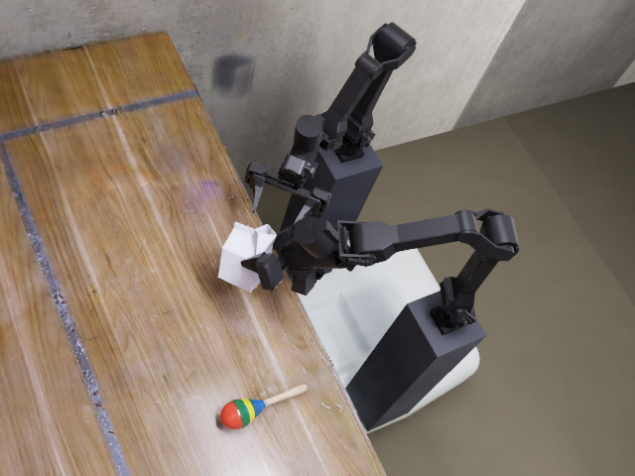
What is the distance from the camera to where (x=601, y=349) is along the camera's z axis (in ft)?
9.176

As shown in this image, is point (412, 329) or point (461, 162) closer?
point (412, 329)

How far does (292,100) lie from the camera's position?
8.194ft

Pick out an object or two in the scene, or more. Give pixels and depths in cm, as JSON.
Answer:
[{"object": "multicoloured maraca", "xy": [236, 419], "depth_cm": 143.7}, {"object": "white milk carton", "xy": [245, 239], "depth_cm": 147.7}]

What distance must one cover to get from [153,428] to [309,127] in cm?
67.8

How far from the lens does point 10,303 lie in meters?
1.512

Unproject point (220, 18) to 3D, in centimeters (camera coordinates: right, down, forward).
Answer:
(-26.1, -59.4, 202.5)

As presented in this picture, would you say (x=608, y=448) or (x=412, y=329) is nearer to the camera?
(x=412, y=329)

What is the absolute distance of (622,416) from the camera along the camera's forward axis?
2673 mm

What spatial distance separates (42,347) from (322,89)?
138.3cm

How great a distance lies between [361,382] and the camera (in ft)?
6.813

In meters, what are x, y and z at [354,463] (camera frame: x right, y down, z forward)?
(0.074, 0.451, 1.497)

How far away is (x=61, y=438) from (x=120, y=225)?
47.8 cm

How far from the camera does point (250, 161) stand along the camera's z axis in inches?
106.46

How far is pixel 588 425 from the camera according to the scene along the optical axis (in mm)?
2624

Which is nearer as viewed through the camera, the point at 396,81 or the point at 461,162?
the point at 396,81

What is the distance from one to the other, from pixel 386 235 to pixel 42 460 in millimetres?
754

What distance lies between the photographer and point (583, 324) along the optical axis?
283.6 cm
